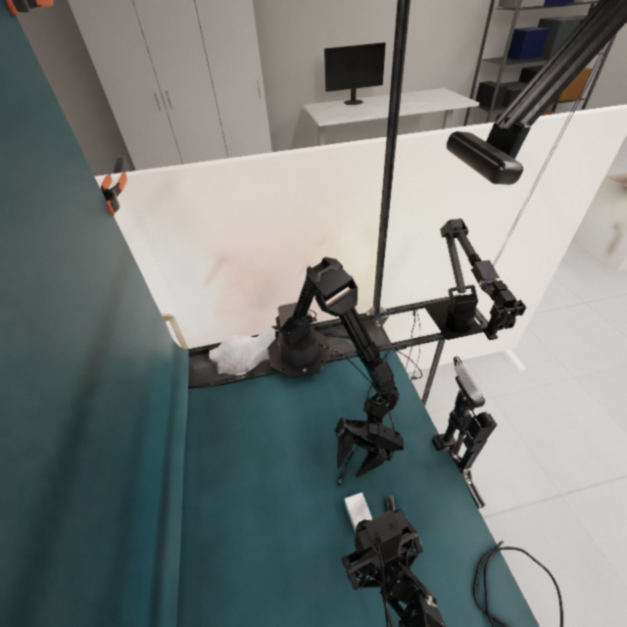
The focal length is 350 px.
Tell me: the black cable at pixel (474, 593) or the white plastic bag at pixel (253, 353), which is nearer the camera? Answer: the black cable
What distance separates pixel (454, 419) from the camera? Answer: 32.8 inches
How far is the black cable at pixel (474, 593) located from the white plastic bag at pixel (253, 353)? Answer: 32.8 inches
Say which is more distant from the camera: pixel (218, 423) or pixel (54, 120). Answer: pixel (218, 423)
